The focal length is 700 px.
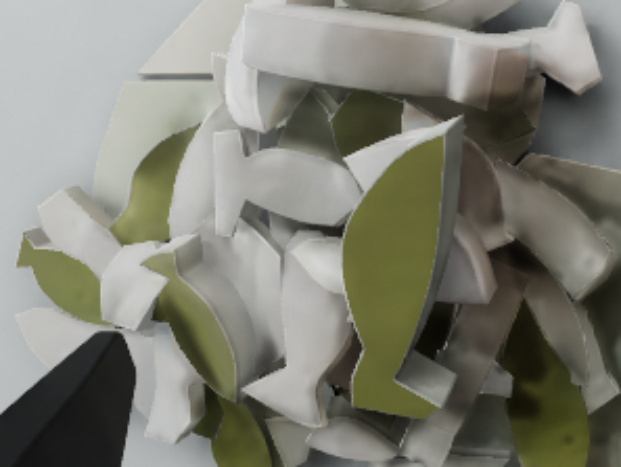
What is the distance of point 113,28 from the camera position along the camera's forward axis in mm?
199

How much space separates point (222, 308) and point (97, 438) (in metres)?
0.061

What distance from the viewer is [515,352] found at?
159 mm

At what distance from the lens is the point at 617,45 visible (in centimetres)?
15.4

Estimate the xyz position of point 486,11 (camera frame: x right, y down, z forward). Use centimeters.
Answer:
(3.9, -5.2, 15.2)

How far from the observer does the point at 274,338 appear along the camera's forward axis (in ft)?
0.525

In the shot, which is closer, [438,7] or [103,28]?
[438,7]

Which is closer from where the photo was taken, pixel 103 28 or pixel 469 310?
pixel 469 310

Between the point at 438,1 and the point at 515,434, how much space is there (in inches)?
4.13

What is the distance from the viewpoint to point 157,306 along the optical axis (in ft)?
0.530

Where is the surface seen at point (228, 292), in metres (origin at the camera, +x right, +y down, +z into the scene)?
(-0.019, 0.013, 0.159)

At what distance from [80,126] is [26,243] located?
3.9cm

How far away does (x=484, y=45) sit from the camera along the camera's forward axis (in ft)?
0.432

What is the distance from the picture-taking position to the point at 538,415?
0.159 m

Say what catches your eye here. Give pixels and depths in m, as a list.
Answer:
- foam fish (254, 185): 0.158 m

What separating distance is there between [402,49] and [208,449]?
0.447ft

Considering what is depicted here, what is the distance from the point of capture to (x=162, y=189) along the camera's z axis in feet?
0.608
